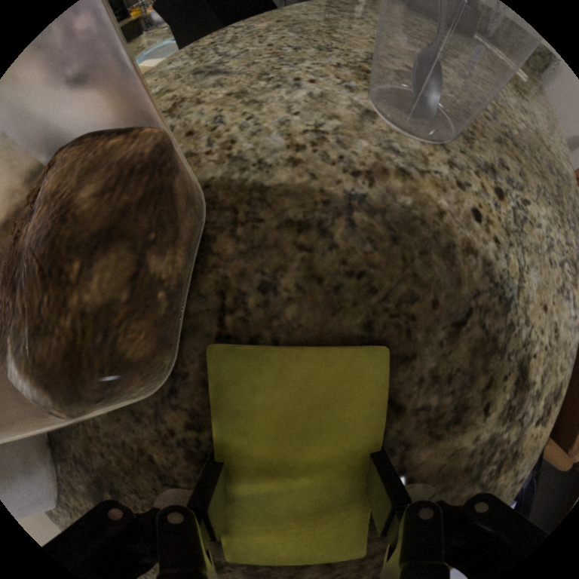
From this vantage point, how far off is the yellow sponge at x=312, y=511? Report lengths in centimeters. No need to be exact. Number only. 7
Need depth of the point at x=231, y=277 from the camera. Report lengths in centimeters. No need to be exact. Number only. 11
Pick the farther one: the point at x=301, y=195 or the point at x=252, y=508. point at x=301, y=195
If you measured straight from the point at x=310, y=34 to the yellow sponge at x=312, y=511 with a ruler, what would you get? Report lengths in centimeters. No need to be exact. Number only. 38
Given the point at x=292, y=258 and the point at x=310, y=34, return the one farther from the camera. point at x=310, y=34
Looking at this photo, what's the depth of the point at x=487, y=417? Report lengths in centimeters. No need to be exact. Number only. 9
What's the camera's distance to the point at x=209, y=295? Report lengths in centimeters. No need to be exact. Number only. 11
